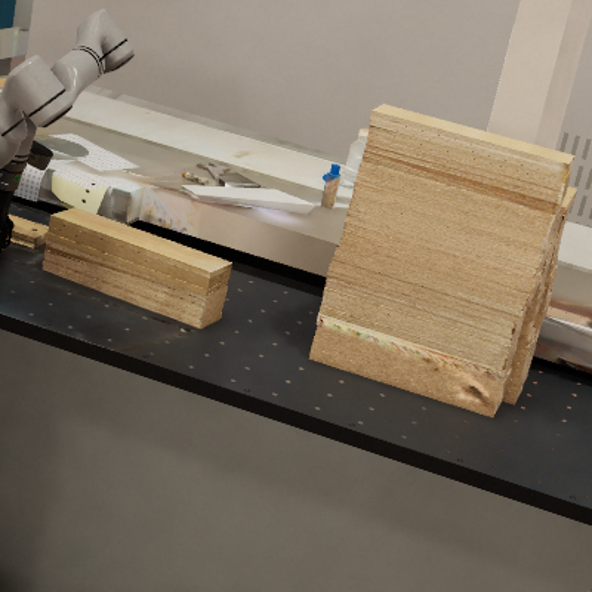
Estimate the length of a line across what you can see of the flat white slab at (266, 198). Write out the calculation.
Physical span ≈ 31.8 cm
Endpoints: (180, 186), (316, 205)
Span in pixels = sqrt((316 - 180)^2 + (205 - 186)^2) = 137 px
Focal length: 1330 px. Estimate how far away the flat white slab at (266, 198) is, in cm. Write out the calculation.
Distance = focal length * physical span / span in pixels = 1330 * 31.8 / 137 = 308.7 cm
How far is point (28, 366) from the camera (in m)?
2.726
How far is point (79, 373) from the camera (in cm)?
269.6
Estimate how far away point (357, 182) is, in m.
2.482
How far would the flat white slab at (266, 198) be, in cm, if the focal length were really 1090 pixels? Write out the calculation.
Distance = focal length * physical span / span in pixels = 1090 * 31.8 / 137 = 253.0 cm
